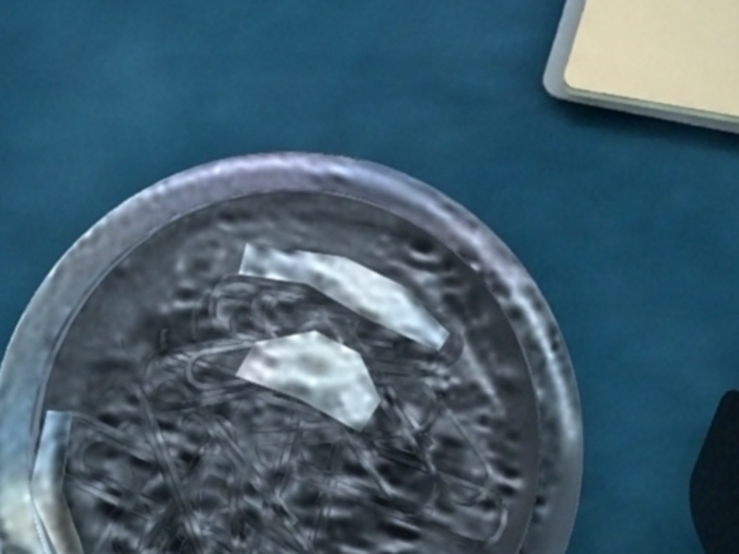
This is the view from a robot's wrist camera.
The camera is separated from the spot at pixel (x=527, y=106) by 12.0 cm.
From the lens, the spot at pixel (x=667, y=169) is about 11.8 cm away.
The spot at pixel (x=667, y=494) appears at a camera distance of 11.0 cm.
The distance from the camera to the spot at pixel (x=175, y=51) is 12.1 cm.
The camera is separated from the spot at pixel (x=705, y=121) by 11.8 cm.
